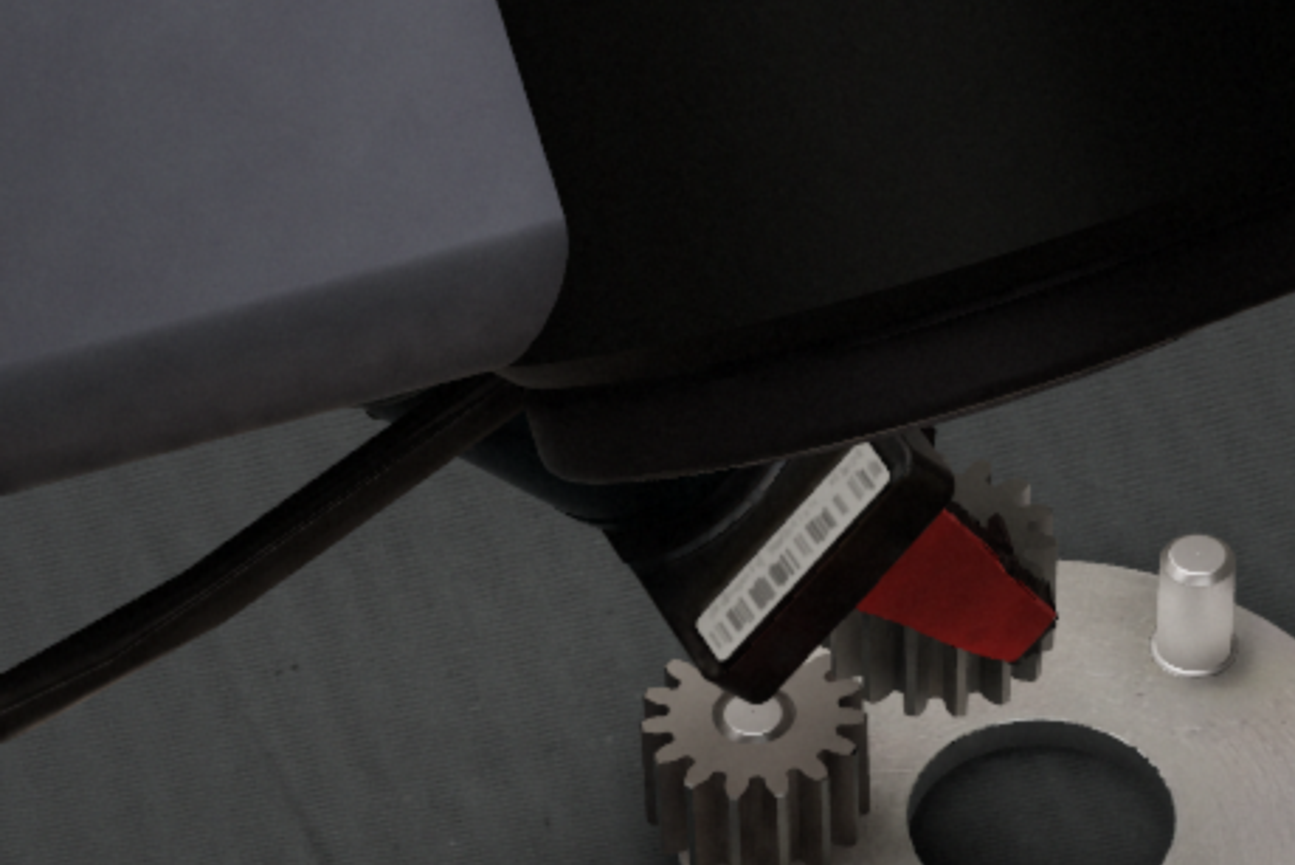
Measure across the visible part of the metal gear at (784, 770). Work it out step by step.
Actual size: about 4.3 cm
Endpoints: (641, 776), (869, 768)
Apparent size = sqrt((869 - 641)^2 + (776 - 768)^2) = 228 px
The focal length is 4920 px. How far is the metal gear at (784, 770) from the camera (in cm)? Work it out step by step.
Depth = focal length * actual size / apparent size = 4920 * 4.3 / 228 = 92.8 cm
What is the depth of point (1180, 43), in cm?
41.3
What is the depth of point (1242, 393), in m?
1.021
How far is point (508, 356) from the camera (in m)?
0.431
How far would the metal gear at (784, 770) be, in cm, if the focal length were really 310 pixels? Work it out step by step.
Depth = focal length * actual size / apparent size = 310 * 4.3 / 228 = 5.8 cm
